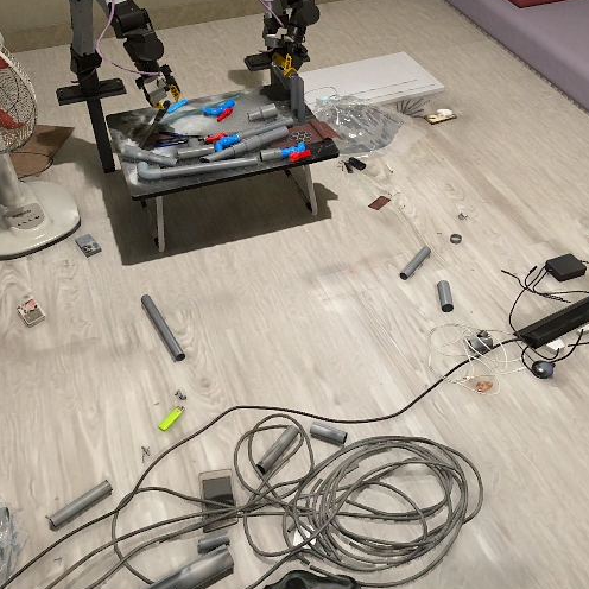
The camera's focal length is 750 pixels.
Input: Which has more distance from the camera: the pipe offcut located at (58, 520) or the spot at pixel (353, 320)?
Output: spot at pixel (353, 320)
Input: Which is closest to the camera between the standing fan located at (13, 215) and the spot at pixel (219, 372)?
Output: spot at pixel (219, 372)
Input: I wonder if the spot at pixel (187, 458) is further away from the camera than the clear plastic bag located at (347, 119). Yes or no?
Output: no
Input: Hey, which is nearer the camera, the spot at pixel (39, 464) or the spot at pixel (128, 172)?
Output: spot at pixel (39, 464)
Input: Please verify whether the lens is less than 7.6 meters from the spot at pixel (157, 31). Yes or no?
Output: yes
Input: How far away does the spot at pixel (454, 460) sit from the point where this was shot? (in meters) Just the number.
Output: 1.69
